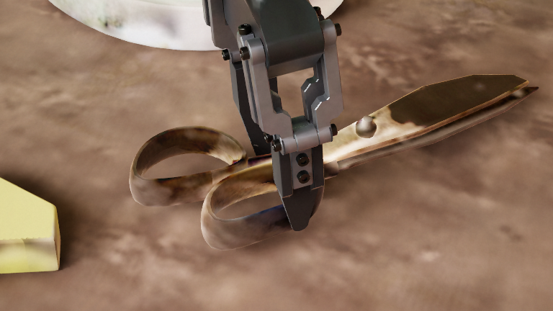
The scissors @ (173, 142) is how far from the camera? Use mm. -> The distance from the camera to the scissors @ (173, 142) is 526 mm.
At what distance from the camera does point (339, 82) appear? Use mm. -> In camera coordinates, point (339, 82) has a depth of 431 mm.
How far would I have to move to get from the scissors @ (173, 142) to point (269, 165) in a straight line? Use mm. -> Between the scissors @ (173, 142) and point (269, 165), the distance is 53 mm.
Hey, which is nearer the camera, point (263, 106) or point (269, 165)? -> Checking point (263, 106) against point (269, 165), the one with less depth is point (263, 106).
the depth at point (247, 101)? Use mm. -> Point (247, 101) has a depth from the camera of 515 mm.
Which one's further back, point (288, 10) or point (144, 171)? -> Out of point (288, 10) and point (144, 171), the one further from the camera is point (144, 171).
